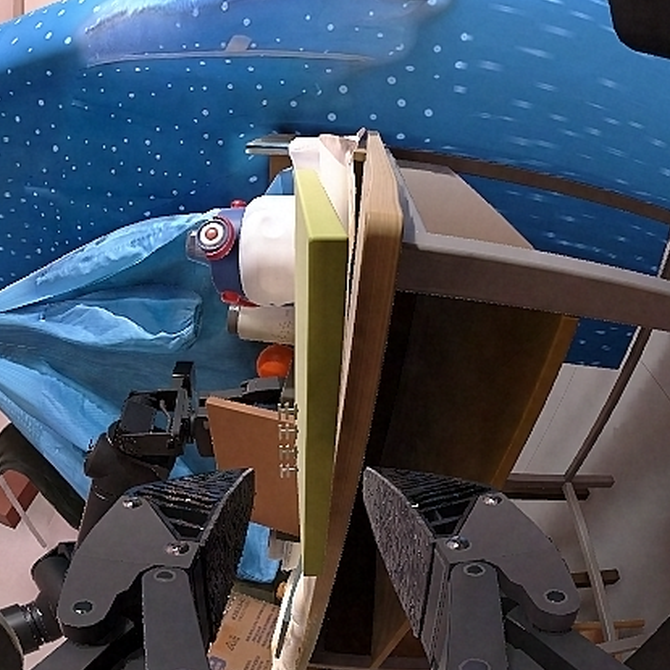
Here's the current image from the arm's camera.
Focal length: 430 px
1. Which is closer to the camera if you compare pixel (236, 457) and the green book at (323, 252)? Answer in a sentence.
The green book at (323, 252) is in front.
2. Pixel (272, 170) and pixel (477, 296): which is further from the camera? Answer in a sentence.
That would be pixel (272, 170).
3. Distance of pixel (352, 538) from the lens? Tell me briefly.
74.7 cm.
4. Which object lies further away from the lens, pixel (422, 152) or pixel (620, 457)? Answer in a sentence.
That's pixel (620, 457).
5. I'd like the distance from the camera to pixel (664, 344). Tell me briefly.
Roughly 78.6 cm.
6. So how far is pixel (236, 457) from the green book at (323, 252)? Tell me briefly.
Somewhere around 40.3 cm.
